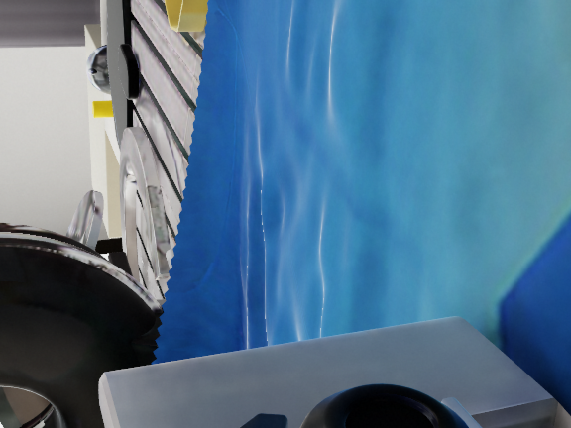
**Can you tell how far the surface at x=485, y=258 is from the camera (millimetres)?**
~206 millimetres

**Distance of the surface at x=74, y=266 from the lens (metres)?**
~0.508 metres

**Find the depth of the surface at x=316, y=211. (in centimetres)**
~30.9 centimetres

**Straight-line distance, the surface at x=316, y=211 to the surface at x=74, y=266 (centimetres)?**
~24.7 centimetres

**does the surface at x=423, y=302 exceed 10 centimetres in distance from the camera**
yep

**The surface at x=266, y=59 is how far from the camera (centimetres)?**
~35.8 centimetres

